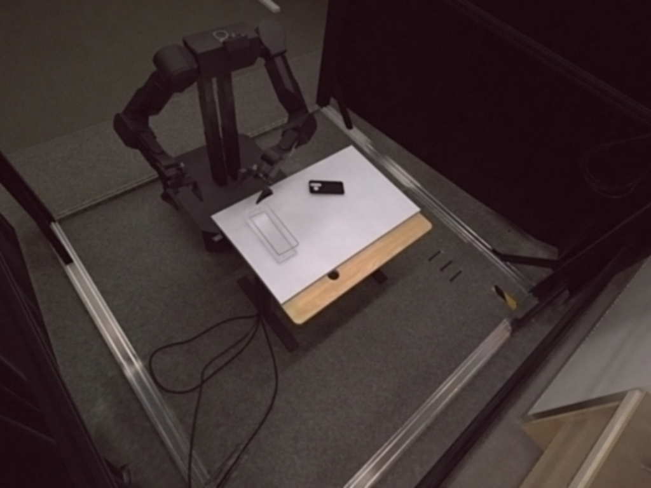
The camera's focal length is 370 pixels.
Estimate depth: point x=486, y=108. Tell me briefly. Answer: It's roughly 2.11 m from the lens.
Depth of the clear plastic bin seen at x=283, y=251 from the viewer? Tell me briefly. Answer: Somewhere near 1.51 m.
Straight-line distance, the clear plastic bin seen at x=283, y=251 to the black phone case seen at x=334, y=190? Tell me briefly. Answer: The distance is about 0.41 m.
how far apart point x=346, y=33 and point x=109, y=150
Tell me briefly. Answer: That's roughly 1.79 m.
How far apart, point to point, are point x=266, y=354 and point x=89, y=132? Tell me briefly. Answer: My estimate is 1.98 m.
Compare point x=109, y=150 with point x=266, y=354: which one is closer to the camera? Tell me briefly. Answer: Point x=266, y=354 sits closer.
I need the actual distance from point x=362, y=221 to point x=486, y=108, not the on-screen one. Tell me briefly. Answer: approx 1.11 m
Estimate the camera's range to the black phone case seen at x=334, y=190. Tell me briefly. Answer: It's roughly 1.72 m from the lens.
